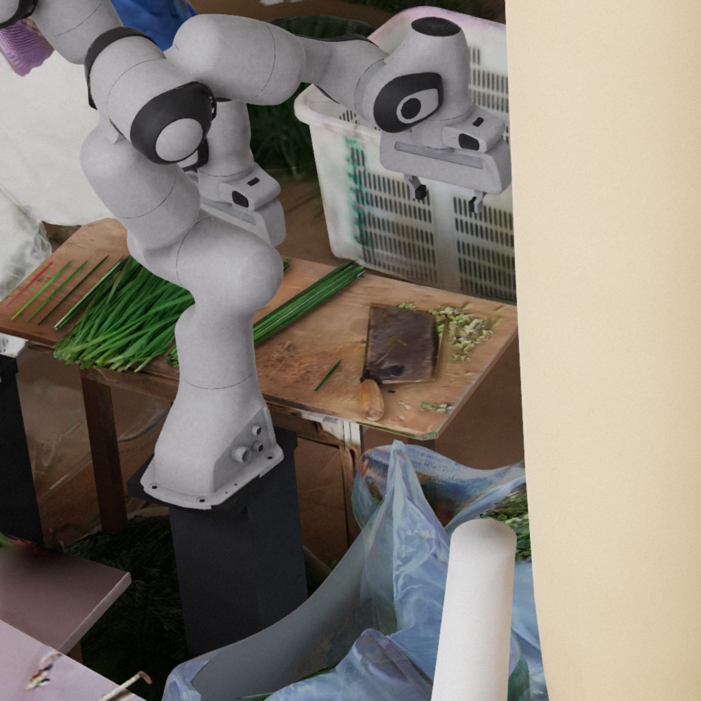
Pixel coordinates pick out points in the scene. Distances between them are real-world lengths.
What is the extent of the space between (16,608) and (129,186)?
79.0cm

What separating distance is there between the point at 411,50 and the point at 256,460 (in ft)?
2.114

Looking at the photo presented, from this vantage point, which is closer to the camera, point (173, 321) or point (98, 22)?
point (98, 22)

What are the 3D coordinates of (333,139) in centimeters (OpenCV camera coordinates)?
(-3.3, -40.3, 495.6)

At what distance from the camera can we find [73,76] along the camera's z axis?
475.6cm

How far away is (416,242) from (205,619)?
1.264 m

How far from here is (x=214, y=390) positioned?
145.28 inches

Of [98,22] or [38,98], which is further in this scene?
[38,98]

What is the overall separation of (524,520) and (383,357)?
34.7cm

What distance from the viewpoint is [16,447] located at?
13.500ft

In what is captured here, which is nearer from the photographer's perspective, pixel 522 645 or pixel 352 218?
pixel 522 645

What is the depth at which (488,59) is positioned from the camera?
520.7 centimetres

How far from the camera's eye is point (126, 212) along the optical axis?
11.272 feet

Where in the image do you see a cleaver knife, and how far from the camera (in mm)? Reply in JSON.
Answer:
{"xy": [404, 350], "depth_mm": 3995}

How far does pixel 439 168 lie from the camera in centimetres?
371.1

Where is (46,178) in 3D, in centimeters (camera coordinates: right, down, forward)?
(-55.5, -31.4, 472.7)

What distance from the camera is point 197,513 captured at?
12.165ft

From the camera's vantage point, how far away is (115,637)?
406.2cm
